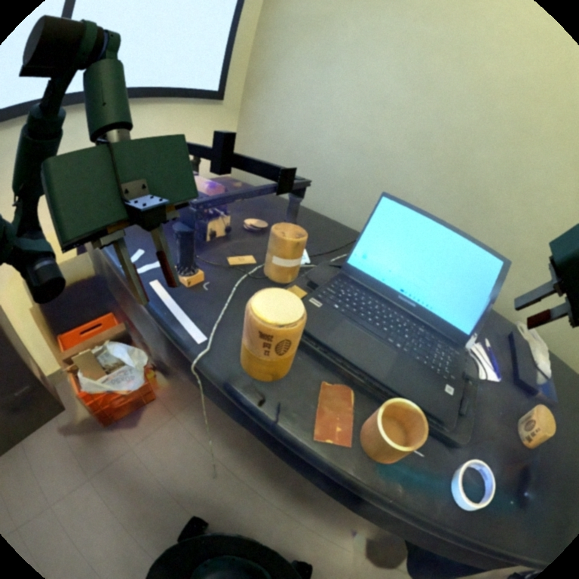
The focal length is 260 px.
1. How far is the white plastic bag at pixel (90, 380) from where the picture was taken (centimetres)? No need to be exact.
I'd estimate 70 cm.
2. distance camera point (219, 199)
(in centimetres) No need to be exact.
Looks like 48 cm.
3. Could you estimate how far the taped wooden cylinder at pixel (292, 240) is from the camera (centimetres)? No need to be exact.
Looks like 54 cm.
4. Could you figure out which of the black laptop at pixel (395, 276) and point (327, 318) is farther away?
The black laptop at pixel (395, 276), it's more distant.
